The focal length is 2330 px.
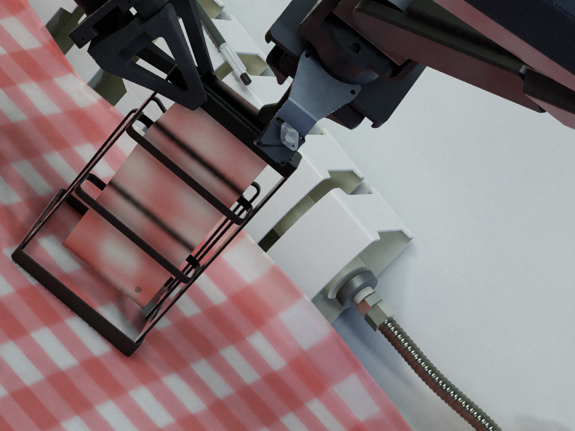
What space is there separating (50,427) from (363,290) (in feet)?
1.37

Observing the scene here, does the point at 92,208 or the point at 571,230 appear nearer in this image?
the point at 92,208

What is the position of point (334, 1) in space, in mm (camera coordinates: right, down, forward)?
(31, -140, 1527)

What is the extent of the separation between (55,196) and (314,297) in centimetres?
28.2

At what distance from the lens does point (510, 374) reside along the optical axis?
198.3 cm

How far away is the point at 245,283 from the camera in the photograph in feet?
6.48

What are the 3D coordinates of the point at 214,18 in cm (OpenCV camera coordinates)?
(-6.6, -17.9, 211.1)

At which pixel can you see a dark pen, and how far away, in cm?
(215, 37), 201.5 cm

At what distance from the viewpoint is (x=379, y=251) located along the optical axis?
6.669ft

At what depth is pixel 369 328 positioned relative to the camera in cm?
205.0

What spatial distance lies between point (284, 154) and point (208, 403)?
325mm

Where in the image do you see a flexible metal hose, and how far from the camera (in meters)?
(371,310), 1.974 meters

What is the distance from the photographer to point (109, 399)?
172.3cm

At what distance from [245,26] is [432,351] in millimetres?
342

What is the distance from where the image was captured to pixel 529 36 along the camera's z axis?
118.3 cm

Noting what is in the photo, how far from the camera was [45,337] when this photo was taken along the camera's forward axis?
67.96 inches

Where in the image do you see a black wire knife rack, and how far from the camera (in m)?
(100, 322), 1.776 m

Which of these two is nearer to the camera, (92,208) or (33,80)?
(92,208)

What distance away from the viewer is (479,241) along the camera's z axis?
1993 mm

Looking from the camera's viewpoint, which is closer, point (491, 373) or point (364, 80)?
point (364, 80)
